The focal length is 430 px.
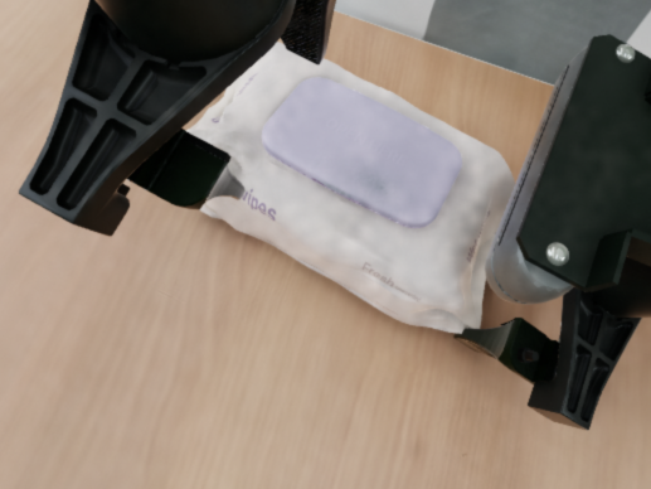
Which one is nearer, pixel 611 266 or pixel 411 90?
pixel 611 266

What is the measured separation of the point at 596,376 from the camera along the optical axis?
187 mm

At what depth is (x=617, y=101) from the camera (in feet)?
0.523

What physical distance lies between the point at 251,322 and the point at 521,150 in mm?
254

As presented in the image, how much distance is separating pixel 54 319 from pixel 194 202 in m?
0.177

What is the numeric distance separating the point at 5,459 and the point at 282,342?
0.518ft

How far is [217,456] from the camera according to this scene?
0.242 metres

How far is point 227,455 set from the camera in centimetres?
24.2

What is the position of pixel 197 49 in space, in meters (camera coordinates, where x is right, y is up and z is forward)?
(-0.036, 0.056, 0.131)

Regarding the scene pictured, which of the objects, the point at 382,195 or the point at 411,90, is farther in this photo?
the point at 411,90

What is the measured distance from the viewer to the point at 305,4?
194mm

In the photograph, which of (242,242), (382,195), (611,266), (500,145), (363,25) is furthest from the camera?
(363,25)

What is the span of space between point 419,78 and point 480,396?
26.2 cm

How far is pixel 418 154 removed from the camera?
24.7 cm

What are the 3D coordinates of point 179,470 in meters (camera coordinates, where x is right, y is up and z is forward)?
(-0.081, -0.127, 0.238)

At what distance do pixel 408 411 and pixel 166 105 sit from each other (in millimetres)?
213

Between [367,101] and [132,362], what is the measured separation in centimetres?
21.0

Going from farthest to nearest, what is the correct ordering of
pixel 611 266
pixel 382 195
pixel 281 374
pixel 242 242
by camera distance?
pixel 242 242
pixel 281 374
pixel 382 195
pixel 611 266

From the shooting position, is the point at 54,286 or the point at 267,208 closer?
the point at 267,208

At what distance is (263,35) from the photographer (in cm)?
13.5

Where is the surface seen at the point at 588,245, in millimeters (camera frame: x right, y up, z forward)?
(90, 0, 139)

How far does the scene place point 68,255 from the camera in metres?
0.287

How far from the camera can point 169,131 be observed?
0.136m
